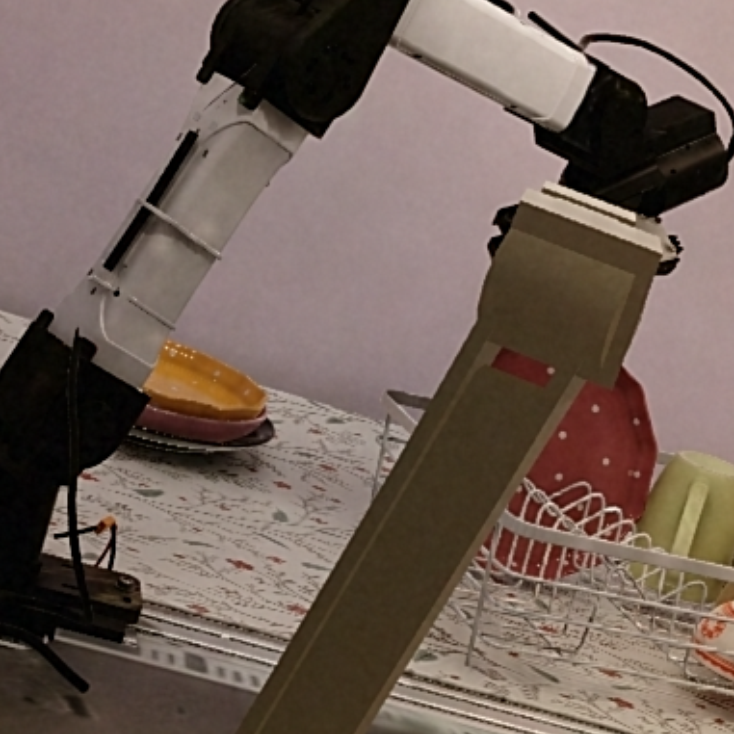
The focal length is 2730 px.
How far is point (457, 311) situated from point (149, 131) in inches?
13.08

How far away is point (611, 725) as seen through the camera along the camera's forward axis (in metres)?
1.86

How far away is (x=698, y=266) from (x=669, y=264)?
1.763ft

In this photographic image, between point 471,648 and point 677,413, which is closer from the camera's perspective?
point 471,648

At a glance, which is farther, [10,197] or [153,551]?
[10,197]

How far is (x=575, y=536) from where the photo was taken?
72.50 inches

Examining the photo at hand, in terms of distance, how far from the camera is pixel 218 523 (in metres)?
2.04

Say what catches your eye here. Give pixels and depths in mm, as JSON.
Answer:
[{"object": "white wire dish rack", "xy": [621, 550], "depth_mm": 1856}]

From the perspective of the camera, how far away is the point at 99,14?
2441 mm

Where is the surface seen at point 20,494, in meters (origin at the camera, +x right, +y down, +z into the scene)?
(-0.214, 0.079, 1.686)

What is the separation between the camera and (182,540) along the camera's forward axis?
6.449 feet

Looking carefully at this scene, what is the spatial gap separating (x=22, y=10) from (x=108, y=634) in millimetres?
900

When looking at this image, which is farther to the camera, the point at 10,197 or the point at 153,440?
the point at 10,197

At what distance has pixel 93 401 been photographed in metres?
1.68

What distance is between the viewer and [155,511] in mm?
2014

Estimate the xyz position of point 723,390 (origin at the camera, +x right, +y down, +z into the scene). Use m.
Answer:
(0.338, 0.022, 2.593)

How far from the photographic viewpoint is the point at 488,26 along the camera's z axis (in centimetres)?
176.8

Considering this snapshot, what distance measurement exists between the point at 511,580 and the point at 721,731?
0.868 feet
